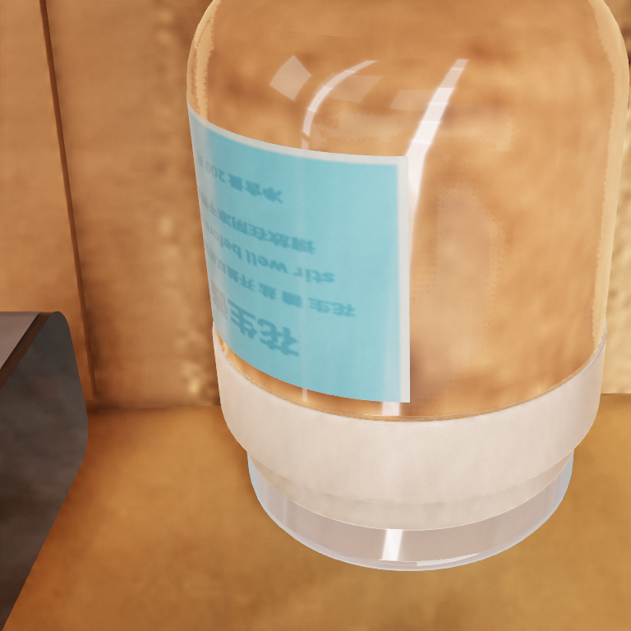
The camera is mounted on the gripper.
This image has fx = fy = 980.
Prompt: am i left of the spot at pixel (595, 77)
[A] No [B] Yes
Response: B

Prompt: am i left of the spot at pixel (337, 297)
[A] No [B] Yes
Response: A

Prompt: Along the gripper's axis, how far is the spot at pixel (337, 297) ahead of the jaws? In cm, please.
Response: 1.4 cm.

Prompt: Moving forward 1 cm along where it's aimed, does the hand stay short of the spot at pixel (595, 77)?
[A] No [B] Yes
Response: B

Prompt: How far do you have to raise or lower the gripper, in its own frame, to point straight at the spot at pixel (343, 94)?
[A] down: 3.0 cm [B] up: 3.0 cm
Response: B

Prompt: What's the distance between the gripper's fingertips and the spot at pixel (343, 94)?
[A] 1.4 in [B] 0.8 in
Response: A

